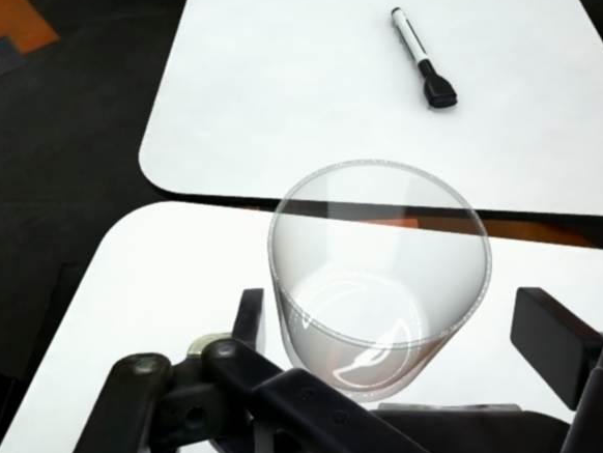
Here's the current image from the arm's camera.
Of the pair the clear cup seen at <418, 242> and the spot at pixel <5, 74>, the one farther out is the spot at pixel <5, 74>.
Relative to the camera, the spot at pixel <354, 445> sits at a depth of 7.4 centimeters.
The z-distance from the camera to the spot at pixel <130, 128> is 122.5 centimeters.
